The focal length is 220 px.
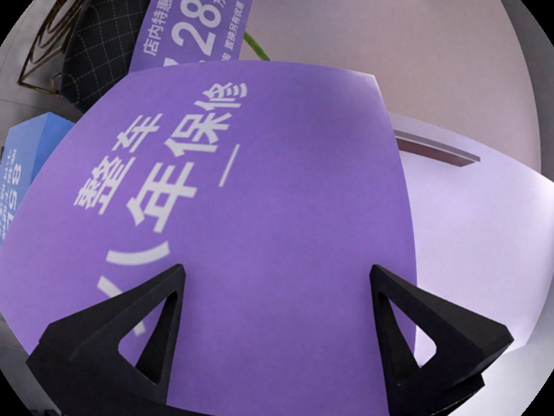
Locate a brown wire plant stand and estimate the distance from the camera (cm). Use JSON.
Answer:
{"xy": [57, 91], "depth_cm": 46.6}

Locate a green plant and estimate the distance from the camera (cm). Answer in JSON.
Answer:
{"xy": [256, 50], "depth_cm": 75.3}

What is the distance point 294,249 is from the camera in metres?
0.117

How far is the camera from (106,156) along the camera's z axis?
0.161 m

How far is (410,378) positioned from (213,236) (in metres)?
0.120

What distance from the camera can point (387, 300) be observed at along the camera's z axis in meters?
0.094

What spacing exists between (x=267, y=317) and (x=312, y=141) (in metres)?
0.125

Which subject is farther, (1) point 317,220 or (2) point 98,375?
(1) point 317,220

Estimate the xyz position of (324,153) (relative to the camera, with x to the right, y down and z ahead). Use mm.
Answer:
(34, -40, 155)

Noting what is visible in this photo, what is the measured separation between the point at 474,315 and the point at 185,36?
0.754 meters

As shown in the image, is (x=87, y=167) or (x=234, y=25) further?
(x=234, y=25)

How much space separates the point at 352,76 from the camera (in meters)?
0.230

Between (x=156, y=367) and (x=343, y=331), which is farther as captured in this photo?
(x=343, y=331)

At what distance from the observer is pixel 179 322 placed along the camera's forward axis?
0.095 metres

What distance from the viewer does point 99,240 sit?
118mm

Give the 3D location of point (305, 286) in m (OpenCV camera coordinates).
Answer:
(0.014, 0.040, 0.107)

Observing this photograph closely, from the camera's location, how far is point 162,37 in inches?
16.59

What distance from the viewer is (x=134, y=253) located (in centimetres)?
11.4

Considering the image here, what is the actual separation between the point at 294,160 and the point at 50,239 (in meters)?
0.217
